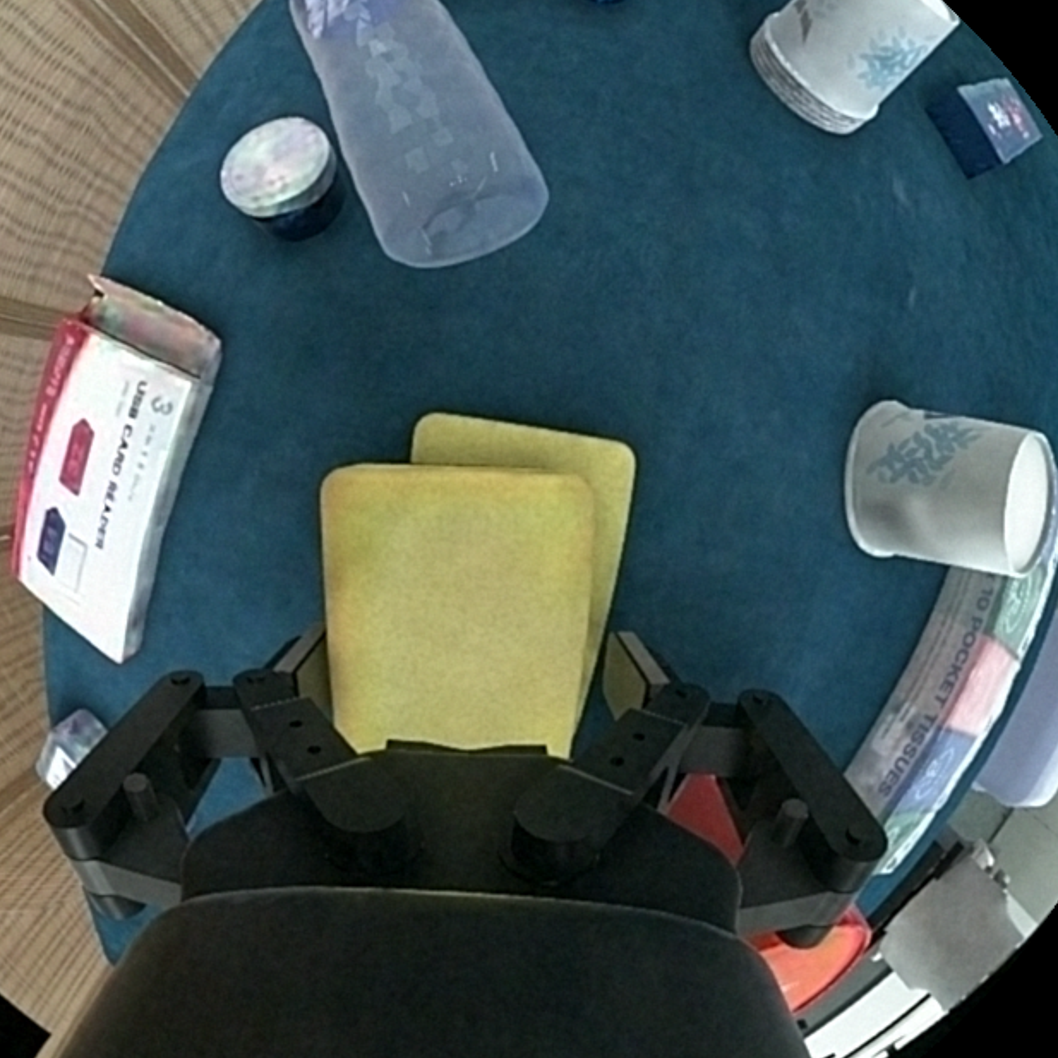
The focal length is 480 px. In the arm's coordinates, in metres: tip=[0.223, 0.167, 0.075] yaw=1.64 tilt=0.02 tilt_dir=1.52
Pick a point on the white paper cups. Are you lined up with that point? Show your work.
White paper cups: pixel (822, 107)
Spot straight below the gripper: (473, 645)
Gap right in the picture ≈ 0.163 m
Gap up in the picture ≈ 0.246 m
Picture right, in the arm's axes = (cos(yaw), sin(yaw)) = (cos(1.64), sin(1.64)) = (-0.069, 0.998)
Picture up, in the arm's axes = (-sin(yaw), cos(yaw)) = (-0.998, -0.069)
Move = gap right × picture right + gap up × picture up = 0.163 × (-0.069, 0.998) + 0.246 × (-0.998, -0.069) = (-0.257, 0.146) m
New position = tip + move = (0.223, 0.167) + (-0.257, 0.146) = (-0.034, 0.313) m
Distance to move = √((-0.257)² + 0.146²) = 0.296 m
Lined up (within 0.02 m)? 0.296 ≥ 0.02, so no
